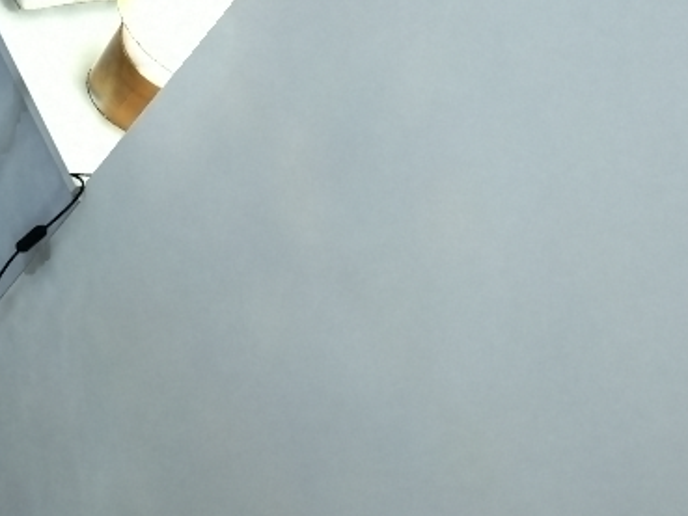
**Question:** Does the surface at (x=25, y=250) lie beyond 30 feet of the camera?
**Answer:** Nope

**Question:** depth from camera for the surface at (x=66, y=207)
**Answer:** 14.4 feet

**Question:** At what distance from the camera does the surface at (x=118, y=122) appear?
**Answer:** 14.7 feet

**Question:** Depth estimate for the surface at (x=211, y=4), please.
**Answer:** 14.0 feet

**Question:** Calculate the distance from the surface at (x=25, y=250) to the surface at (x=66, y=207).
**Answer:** 0.4 feet

